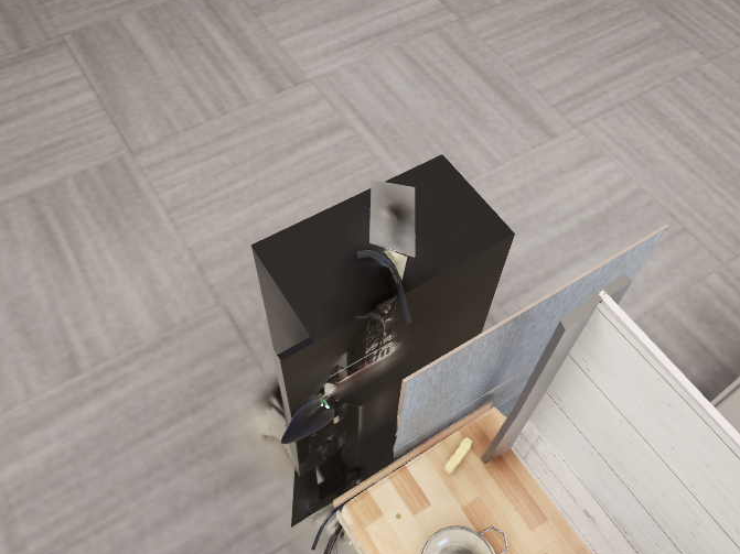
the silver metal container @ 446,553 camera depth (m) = 0.89
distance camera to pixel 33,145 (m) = 2.05
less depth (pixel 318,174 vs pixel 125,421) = pixel 125,421
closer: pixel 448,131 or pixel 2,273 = pixel 2,273
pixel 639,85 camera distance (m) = 2.25
